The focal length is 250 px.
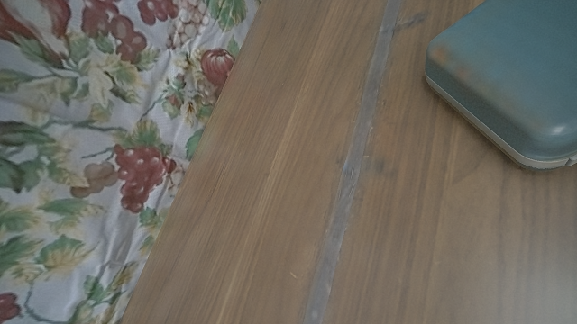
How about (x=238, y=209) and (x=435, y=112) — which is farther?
(x=238, y=209)

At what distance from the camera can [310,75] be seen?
0.319 m

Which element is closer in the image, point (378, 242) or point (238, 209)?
point (378, 242)

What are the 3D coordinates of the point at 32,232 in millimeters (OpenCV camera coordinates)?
(-268, 74, 261)

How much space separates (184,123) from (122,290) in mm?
250

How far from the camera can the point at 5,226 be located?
24.6 centimetres

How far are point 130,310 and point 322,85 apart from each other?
1.287 ft

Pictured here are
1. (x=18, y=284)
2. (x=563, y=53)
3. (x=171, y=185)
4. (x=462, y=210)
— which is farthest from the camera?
(x=171, y=185)

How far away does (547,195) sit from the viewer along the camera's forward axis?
154 millimetres

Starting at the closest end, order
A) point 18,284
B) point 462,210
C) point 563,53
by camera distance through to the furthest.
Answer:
point 563,53, point 462,210, point 18,284

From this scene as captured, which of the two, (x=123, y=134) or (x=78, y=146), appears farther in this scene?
(x=123, y=134)

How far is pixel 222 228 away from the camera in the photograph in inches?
11.89

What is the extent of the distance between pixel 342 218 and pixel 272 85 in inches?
8.59

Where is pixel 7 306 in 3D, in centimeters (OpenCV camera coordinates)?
(-29.9, 15.4, 26.5)

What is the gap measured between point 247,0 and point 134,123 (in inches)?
11.67

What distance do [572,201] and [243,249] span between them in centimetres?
25.9

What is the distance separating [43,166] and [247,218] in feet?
0.713

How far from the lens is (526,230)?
0.153 m

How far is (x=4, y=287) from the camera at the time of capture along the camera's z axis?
259 mm

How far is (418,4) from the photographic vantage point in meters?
0.266

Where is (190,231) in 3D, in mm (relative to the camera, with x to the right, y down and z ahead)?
(-130, 93, 333)

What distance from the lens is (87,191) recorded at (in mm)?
292

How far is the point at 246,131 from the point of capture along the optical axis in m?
0.348
